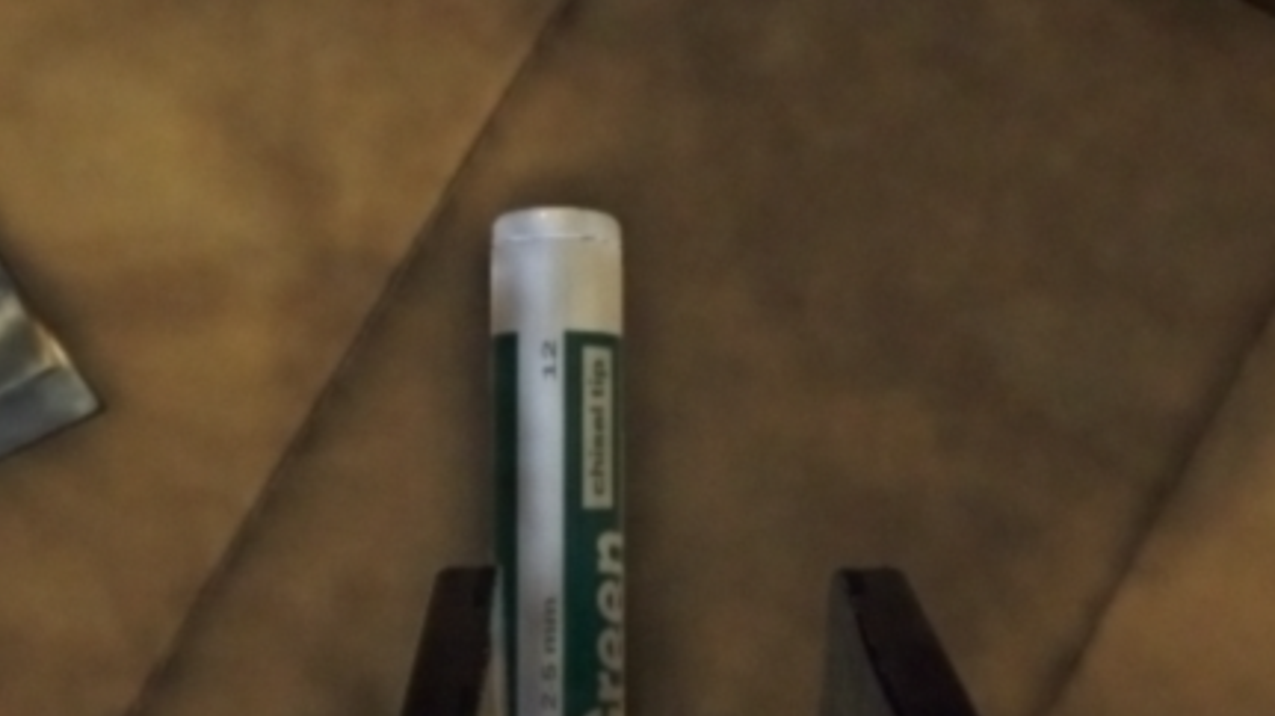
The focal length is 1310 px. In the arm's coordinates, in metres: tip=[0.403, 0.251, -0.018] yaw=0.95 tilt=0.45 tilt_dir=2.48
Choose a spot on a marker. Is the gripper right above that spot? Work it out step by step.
Marker: pixel (581, 637)
Going straight down, the gripper lands at: (632, 605)
Offset right in the image ≈ -0.008 m
Offset up in the image ≈ -0.003 m
Image right, in the arm's axes = (cos(yaw), sin(yaw)) = (cos(0.95), sin(0.95)) = (0.582, 0.813)
Image up, in the arm's axes = (-sin(yaw), cos(yaw)) = (-0.813, 0.582)
Move = offset right * image right + offset up * image up = -0.008 * (0.582, 0.813) + (-0.003) * (-0.813, 0.582) = (-0.002, -0.008) m
Goal = tip + move = (0.403, 0.251) + (-0.002, -0.008) = (0.401, 0.243) m
Distance to move = sqrt((-0.002)^2 + (-0.008)^2) = 0.008 m
Lined up (within 0.02 m)? 0.008 < 0.02, so yes
